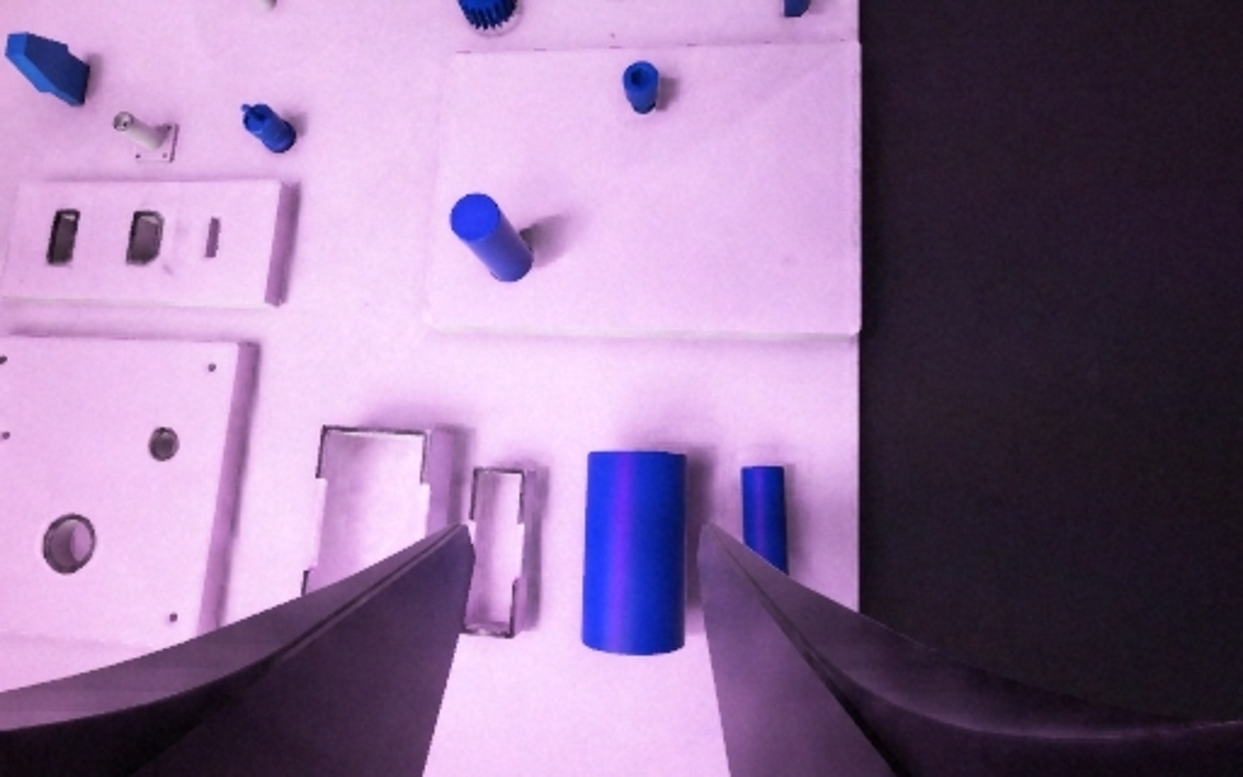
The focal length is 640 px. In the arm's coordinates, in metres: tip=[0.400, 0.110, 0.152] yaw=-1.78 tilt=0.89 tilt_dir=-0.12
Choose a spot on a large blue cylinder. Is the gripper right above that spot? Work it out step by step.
Large blue cylinder: at (629, 535)
Spot straight below the gripper: (622, 522)
Gap right in the picture: about 0.002 m
Gap up in the picture: about -0.005 m
Picture right, in the arm's axes = (cos(yaw), sin(yaw)) = (cos(-1.78), sin(-1.78)) = (-0.208, -0.978)
Picture up, in the arm's axes = (-sin(yaw), cos(yaw)) = (0.978, -0.208)
Move = gap right * picture right + gap up * picture up = 0.002 * (-0.208, -0.978) + (-0.005) * (0.978, -0.208) = (-0.005, -0.001) m
Goal = tip + move = (0.400, 0.110) + (-0.005, -0.001) = (0.395, 0.109) m
Length of the move = sqrt((-0.005)^2 + (-0.001)^2) = 0.005 m
Lined up (within 0.02 m)? 0.005 < 0.02, so yes
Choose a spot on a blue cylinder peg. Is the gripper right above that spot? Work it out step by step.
Blue cylinder peg: at (494, 236)
Spot straight below the gripper: (622, 522)
Gap right in the picture: about -0.037 m
Gap up in the picture: about 0.084 m
Picture right, in the arm's axes = (cos(yaw), sin(yaw)) = (cos(-1.78), sin(-1.78)) = (-0.208, -0.978)
Picture up, in the arm's axes = (-sin(yaw), cos(yaw)) = (0.978, -0.208)
Move = gap right * picture right + gap up * picture up = -0.037 * (-0.208, -0.978) + 0.084 * (0.978, -0.208) = (0.090, 0.019) m
Goal = tip + move = (0.400, 0.110) + (0.090, 0.019) = (0.490, 0.129) m
Length of the move = sqrt(0.090^2 + 0.019^2) = 0.092 m
Lined up (within 0.02 m)? 0.092 >= 0.02, so no
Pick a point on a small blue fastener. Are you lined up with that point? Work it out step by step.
Small blue fastener: at (632, 78)
Spot straight below the gripper: (622, 522)
Gap right in the picture: about 0.002 m
Gap up in the picture: about 0.148 m
Picture right, in the arm's axes = (cos(yaw), sin(yaw)) = (cos(-1.78), sin(-1.78)) = (-0.208, -0.978)
Picture up, in the arm's axes = (-sin(yaw), cos(yaw)) = (0.978, -0.208)
Move = gap right * picture right + gap up * picture up = 0.002 * (-0.208, -0.978) + 0.148 * (0.978, -0.208) = (0.144, -0.033) m
Goal = tip + move = (0.400, 0.110) + (0.144, -0.033) = (0.544, 0.077) m
Length of the move = sqrt(0.144^2 + (-0.033)^2) = 0.148 m
Lined up (within 0.02 m)? 0.148 >= 0.02, so no
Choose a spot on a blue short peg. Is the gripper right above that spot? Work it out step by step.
Blue short peg: at (268, 120)
Spot straight below the gripper: (622, 522)
Gap right in the picture: about -0.140 m
Gap up in the picture: about 0.151 m
Picture right, in the arm's axes = (cos(yaw), sin(yaw)) = (cos(-1.78), sin(-1.78)) = (-0.208, -0.978)
Picture up, in the arm's axes = (-sin(yaw), cos(yaw)) = (0.978, -0.208)
Move = gap right * picture right + gap up * picture up = -0.140 * (-0.208, -0.978) + 0.151 * (0.978, -0.208) = (0.177, 0.106) m
Goal = tip + move = (0.400, 0.110) + (0.177, 0.106) = (0.577, 0.216) m
Length of the move = sqrt(0.177^2 + 0.106^2) = 0.206 m
Lined up (within 0.02 m)? 0.206 >= 0.02, so no
